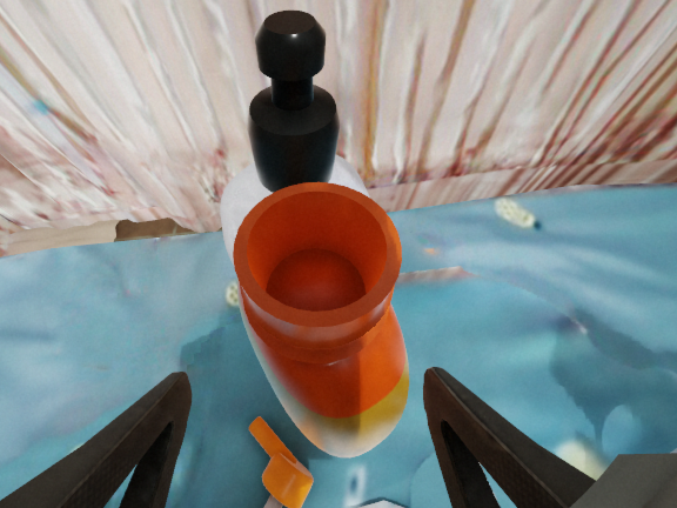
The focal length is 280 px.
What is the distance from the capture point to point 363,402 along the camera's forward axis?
54mm

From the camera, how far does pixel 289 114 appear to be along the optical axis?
8.8 cm

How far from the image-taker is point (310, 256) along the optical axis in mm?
59

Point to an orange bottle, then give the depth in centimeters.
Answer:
[317, 238], 5.7 centimeters

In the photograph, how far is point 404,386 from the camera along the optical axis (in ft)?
0.202

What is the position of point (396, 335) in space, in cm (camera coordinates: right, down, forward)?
(1.1, 1.6, 5.7)

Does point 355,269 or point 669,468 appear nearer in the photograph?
point 669,468

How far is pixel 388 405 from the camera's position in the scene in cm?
5.8

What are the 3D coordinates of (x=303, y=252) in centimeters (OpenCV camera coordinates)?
(-0.8, -0.1, 5.9)

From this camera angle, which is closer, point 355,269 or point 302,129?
point 355,269

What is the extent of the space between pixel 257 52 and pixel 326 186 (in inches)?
2.26

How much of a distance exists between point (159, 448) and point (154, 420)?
0.050 feet

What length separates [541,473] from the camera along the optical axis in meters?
0.060

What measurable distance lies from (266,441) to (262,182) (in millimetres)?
184

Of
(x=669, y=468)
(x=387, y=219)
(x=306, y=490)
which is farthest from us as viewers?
(x=306, y=490)

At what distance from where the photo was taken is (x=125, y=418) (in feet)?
0.209

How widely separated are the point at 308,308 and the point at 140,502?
75mm

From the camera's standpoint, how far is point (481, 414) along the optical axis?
0.077 metres
